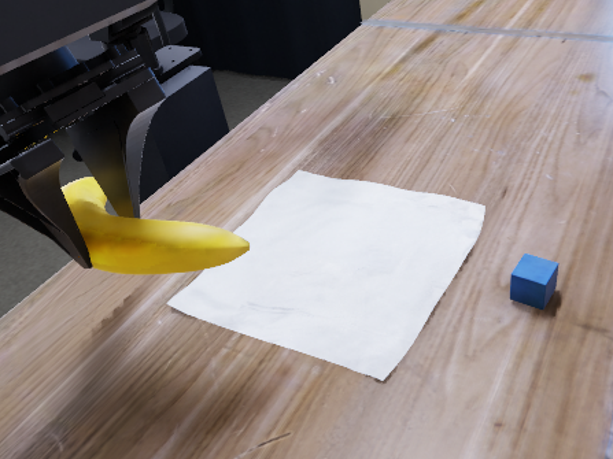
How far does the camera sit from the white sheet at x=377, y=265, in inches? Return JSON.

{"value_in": 19.0}

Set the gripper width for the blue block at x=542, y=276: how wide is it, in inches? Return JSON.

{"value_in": 1.4}

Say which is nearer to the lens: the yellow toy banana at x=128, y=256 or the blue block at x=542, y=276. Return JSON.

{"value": "yellow toy banana"}

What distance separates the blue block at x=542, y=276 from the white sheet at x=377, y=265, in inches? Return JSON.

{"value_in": 5.2}

